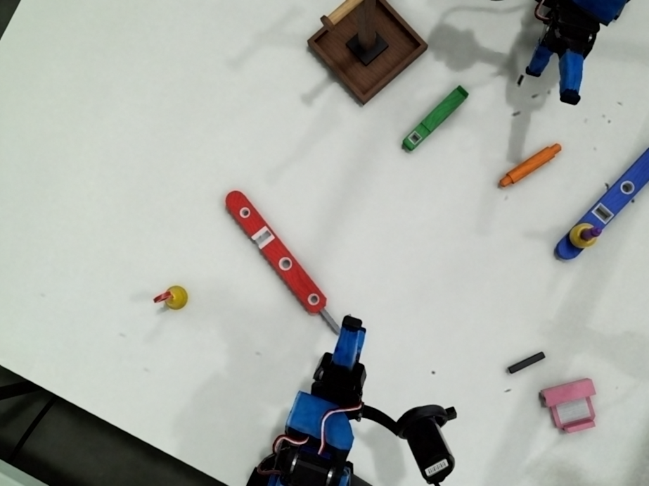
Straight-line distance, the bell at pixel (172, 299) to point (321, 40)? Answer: about 0.35 metres
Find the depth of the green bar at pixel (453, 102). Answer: about 0.83 metres
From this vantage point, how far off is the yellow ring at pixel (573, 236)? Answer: about 0.79 metres
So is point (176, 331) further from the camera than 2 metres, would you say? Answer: no
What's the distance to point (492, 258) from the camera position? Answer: about 0.83 metres
